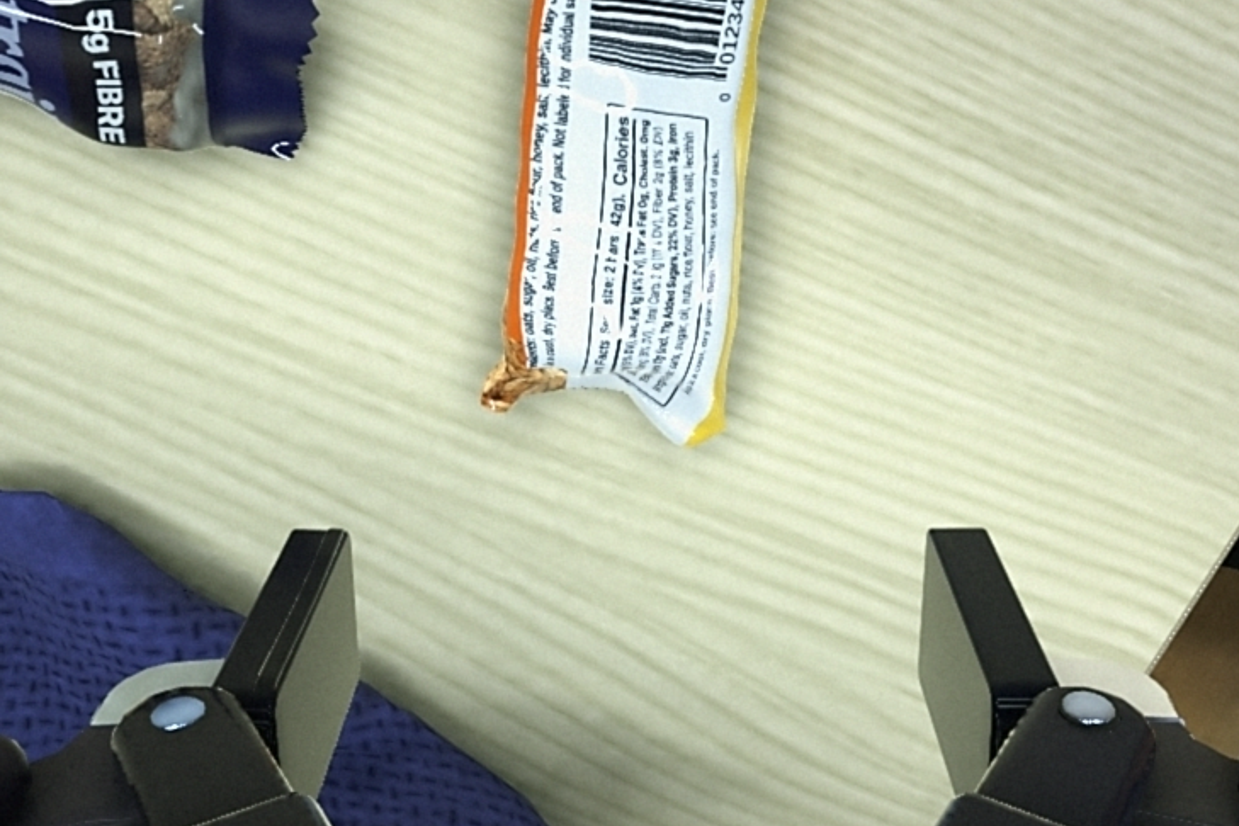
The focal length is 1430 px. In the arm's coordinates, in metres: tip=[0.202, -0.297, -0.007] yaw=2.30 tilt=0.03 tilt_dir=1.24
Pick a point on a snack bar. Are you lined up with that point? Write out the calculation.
Snack bar: at (223, 79)
Where the gripper would land: (636, 354)
Gap right in the picture ~ -0.072 m
Gap up in the picture ~ 0.048 m
Picture right, in the arm's axes = (cos(yaw), sin(yaw)) = (cos(2.30), sin(2.30)) = (-0.666, 0.746)
Picture up, in the arm's axes = (-sin(yaw), cos(yaw)) = (-0.746, -0.666)
Move = gap right * picture right + gap up * picture up = -0.072 * (-0.666, 0.746) + 0.048 * (-0.746, -0.666) = (0.012, -0.086) m
Goal = tip + move = (0.202, -0.297) + (0.012, -0.086) = (0.214, -0.383) m
Length of the move = sqrt(0.012**2 + (-0.086)**2) = 0.087 m
Lined up (within 0.02 m)? 0.087 >= 0.02, so no
